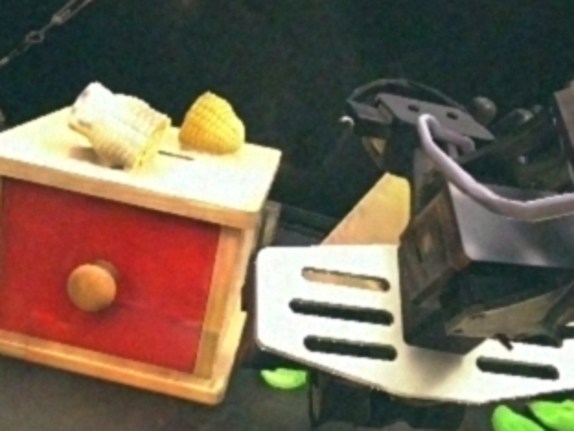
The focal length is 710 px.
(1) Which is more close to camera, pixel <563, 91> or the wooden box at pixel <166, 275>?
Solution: pixel <563, 91>
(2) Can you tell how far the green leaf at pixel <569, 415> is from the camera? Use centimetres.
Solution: approximately 43.1 cm
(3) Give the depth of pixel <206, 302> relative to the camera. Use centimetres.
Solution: approximately 36.7 cm
